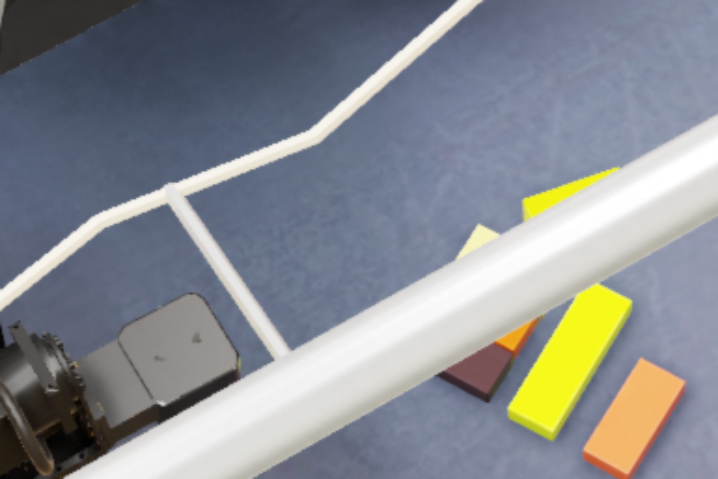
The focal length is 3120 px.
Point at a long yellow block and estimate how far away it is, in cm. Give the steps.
Pixel: (549, 407)
Edge pixels: (528, 428), (611, 291)
Size in the image = sqrt((611 - 528)**2 + (428 - 291)**2) = 160 px
True size ~ 9.2 cm
Depth = focal length * true size / size in the image = 3120 * 9.2 / 160 = 179.4 cm
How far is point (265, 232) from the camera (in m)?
1.783
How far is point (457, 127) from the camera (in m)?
1.806
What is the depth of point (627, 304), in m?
1.730
